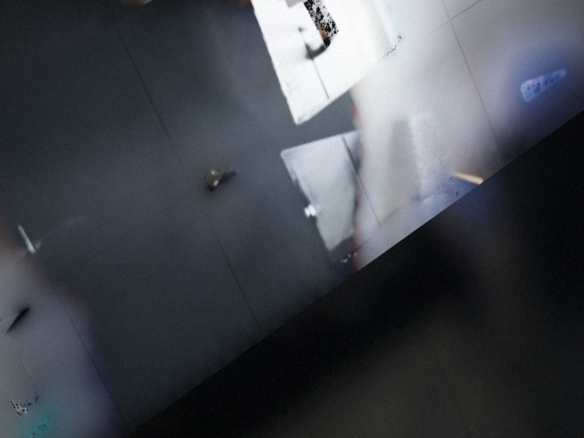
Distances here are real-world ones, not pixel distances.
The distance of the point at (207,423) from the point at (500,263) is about 0.7 meters.
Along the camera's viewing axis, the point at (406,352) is 3.5 meters out.
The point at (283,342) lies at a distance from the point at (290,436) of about 0.2 meters.
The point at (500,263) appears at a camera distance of 3.6 meters.
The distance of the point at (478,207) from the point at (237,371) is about 0.6 meters.
